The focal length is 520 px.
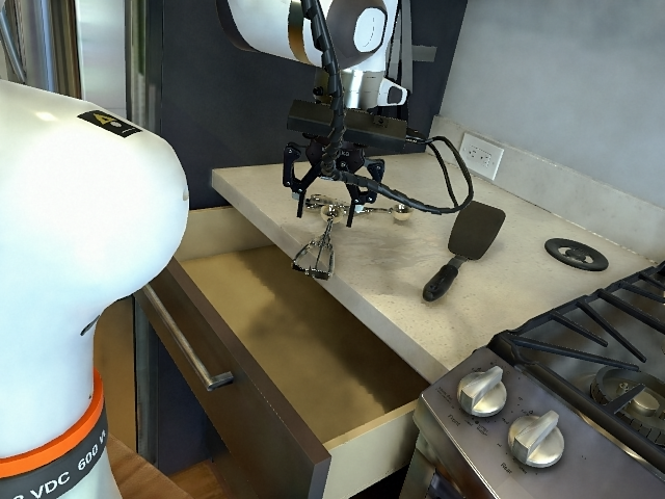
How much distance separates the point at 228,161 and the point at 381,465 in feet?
2.219

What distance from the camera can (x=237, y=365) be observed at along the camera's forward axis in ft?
2.111

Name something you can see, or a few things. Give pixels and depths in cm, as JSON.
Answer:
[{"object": "silver metal utensil", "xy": [333, 217], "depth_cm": 88.3}, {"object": "black spatula", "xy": [477, 228], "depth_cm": 91.3}, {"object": "range knob", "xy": [534, 439], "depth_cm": 48.5}]

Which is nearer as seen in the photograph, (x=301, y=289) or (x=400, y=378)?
(x=400, y=378)

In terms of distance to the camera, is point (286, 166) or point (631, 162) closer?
point (286, 166)

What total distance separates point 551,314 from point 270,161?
68.6cm

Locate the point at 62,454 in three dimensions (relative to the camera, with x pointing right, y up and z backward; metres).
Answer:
(-0.188, -0.143, -0.360)

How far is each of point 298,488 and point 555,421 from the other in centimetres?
27.7

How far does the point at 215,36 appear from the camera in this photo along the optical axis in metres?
0.941

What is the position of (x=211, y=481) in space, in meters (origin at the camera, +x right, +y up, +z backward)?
(-0.338, -0.649, -1.444)

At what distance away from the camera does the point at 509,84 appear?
1.212 metres

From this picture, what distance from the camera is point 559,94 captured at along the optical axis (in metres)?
1.122

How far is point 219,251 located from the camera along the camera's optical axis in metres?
1.127

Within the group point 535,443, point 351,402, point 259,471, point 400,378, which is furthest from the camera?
point 400,378

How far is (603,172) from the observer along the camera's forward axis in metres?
1.077

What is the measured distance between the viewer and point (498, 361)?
595 millimetres

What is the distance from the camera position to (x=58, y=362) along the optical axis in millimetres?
325

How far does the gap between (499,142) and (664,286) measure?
21.38 inches
